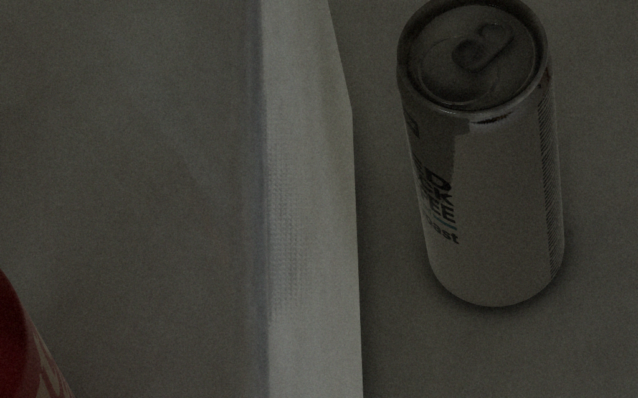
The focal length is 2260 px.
Checking the surface at (238, 5) against the tall can at (460, 59), the one with less depth is the surface at (238, 5).
Looking at the surface at (549, 369) and the surface at (201, 367), what sits nearer the lens is the surface at (201, 367).
Measured point to point, the tall can at (460, 59) and the surface at (549, 369) are 16 centimeters apart.
The surface at (296, 122) appears at a camera distance of 73 centimeters.
